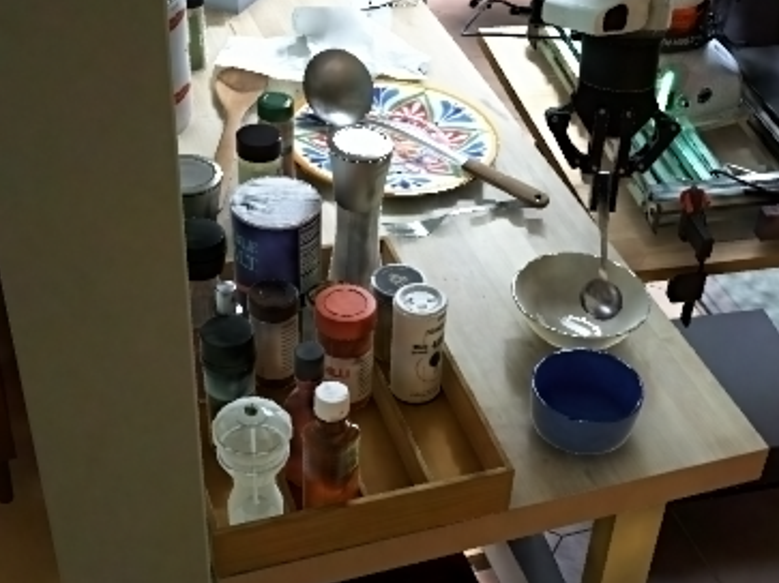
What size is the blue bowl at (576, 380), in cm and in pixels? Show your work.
True size ≈ 10.9 cm
Edges: (530, 400), (643, 400)
Size in pixels = 643 - 530 = 113 px
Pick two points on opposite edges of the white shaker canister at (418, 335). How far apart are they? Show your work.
True size ≈ 11.9 cm
Edges: (415, 404), (421, 283)
Size in pixels = √((421 - 415)² + (404 - 283)²) = 121 px
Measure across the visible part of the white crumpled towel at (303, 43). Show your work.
True size ≈ 24.5 cm
Edges: (227, 43), (407, 43)
Size in pixels = 407 - 227 = 180 px
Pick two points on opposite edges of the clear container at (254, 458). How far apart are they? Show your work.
True size ≈ 5.5 cm
Edges: (221, 465), (289, 451)
Size in pixels = √((289 - 221)² + (465 - 451)²) = 69 px
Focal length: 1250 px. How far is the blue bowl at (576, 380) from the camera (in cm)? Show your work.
Distance = focal length × true size / size in pixels = 1250 × 10.9 / 113 = 120.6 cm
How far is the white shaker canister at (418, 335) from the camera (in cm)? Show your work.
Distance = focal length × true size / size in pixels = 1250 × 11.9 / 121 = 122.9 cm
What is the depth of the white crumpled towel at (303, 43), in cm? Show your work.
Distance = focal length × true size / size in pixels = 1250 × 24.5 / 180 = 170.1 cm
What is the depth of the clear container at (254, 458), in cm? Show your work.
Distance = focal length × true size / size in pixels = 1250 × 5.5 / 69 = 99.6 cm
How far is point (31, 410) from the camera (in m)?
0.816
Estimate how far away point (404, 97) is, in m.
1.627
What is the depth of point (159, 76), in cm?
69.8
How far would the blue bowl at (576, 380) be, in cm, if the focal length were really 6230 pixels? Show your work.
Distance = focal length × true size / size in pixels = 6230 × 10.9 / 113 = 600.9 cm
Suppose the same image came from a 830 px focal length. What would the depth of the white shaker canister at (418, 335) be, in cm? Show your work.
Distance = focal length × true size / size in pixels = 830 × 11.9 / 121 = 81.6 cm
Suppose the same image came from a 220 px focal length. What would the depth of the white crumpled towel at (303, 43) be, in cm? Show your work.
Distance = focal length × true size / size in pixels = 220 × 24.5 / 180 = 29.9 cm
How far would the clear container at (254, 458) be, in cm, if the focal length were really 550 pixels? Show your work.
Distance = focal length × true size / size in pixels = 550 × 5.5 / 69 = 43.8 cm
